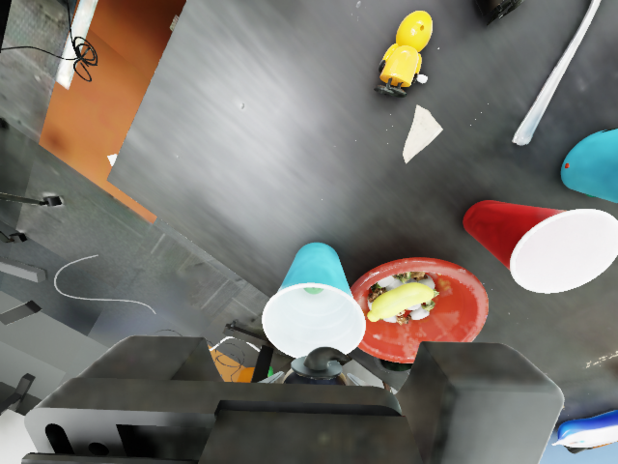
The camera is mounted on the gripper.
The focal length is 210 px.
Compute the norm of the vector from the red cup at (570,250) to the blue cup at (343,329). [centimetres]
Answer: 22.4
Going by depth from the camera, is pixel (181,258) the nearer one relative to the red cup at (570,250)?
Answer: no
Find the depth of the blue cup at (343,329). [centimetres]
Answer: 22.5
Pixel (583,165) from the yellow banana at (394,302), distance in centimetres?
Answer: 23.5
